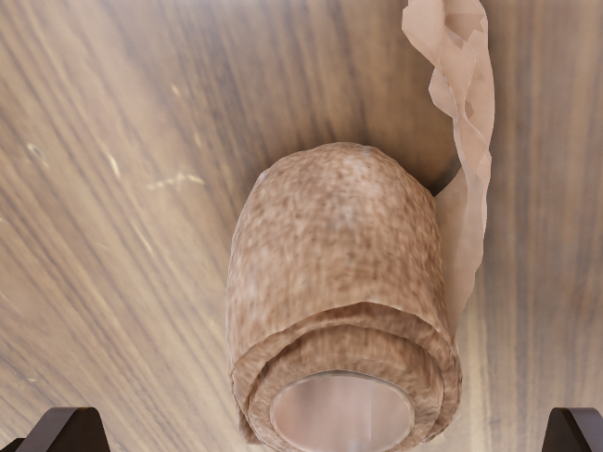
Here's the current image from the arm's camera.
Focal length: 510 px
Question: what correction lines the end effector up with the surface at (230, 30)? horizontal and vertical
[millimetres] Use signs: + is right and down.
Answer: (-29, -70)

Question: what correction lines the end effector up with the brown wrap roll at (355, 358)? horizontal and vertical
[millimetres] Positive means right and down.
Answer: (6, -10)

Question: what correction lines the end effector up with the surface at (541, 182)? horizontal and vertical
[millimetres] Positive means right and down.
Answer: (67, -24)

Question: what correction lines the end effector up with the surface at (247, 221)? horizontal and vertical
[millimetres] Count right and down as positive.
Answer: (-23, -24)

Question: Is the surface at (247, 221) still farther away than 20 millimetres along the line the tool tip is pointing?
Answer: yes

